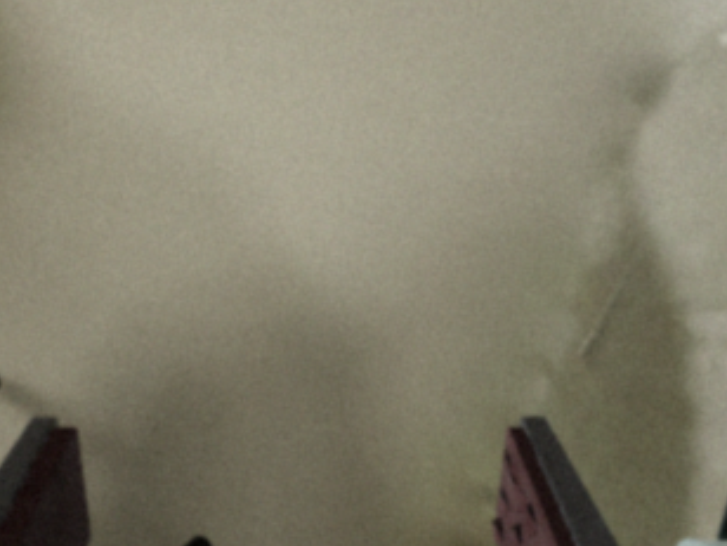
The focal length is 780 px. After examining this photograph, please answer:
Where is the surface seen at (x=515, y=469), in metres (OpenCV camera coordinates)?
(0.020, 0.025, 0.103)

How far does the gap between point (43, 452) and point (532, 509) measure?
0.062 m

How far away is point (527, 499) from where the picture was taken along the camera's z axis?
97 millimetres

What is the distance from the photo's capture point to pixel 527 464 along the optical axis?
3.93 inches

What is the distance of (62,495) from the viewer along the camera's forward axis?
98mm

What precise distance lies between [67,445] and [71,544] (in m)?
0.014

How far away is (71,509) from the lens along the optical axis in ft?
0.334

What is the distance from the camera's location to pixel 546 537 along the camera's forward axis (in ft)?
0.294

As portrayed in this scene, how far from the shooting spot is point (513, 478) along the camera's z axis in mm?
102

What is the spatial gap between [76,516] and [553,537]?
0.062 meters

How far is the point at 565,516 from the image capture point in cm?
9.1

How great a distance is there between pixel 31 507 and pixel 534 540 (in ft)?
0.195

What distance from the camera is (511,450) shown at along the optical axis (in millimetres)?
105

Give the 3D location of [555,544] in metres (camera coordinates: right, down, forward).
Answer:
(0.021, 0.030, 0.087)

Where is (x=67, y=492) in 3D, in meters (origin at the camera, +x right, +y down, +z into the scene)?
(-0.039, 0.029, 0.100)

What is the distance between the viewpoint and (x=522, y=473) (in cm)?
10.0
